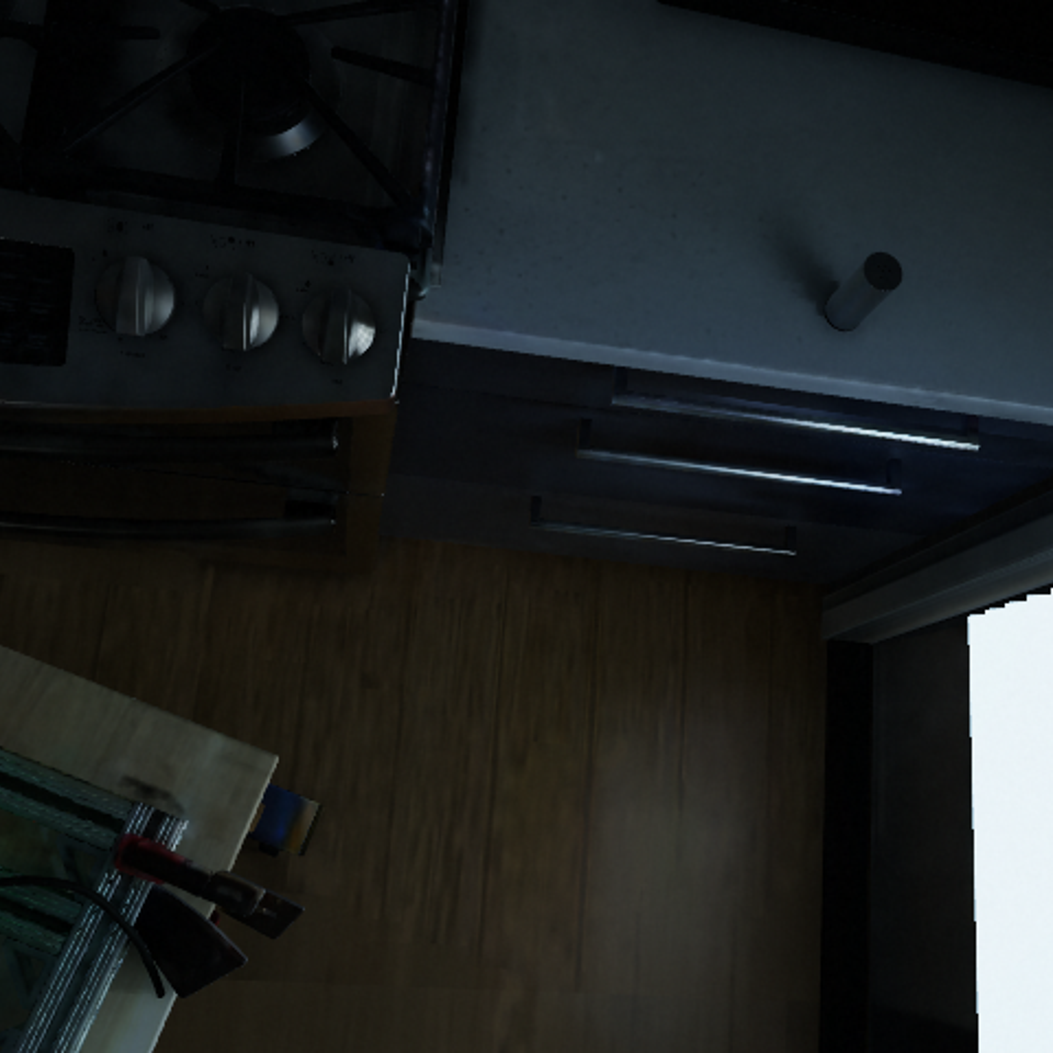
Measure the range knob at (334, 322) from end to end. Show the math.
True size ~ 5.0 cm
Opposite edges: (312, 300), (363, 351)
Size in the image = sqrt((363 - 312)**2 + (351 - 300)**2) = 72 px
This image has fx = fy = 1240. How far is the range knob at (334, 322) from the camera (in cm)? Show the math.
Depth = focal length * true size / size in the image = 1240 * 5.0 / 72 = 86.1 cm
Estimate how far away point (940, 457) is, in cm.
124.8
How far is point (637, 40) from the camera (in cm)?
103.1
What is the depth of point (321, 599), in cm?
175.6
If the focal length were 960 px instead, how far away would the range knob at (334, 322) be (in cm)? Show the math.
Depth = focal length * true size / size in the image = 960 * 5.0 / 72 = 66.7 cm
